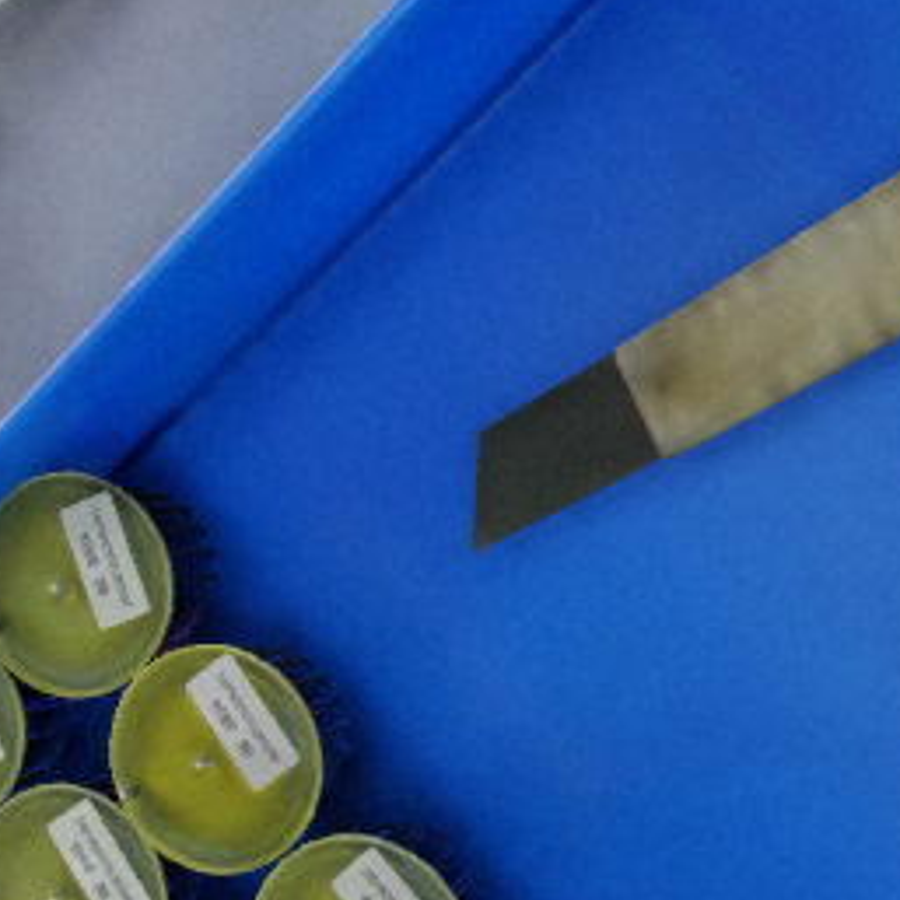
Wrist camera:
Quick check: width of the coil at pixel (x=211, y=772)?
3.6 centimetres.
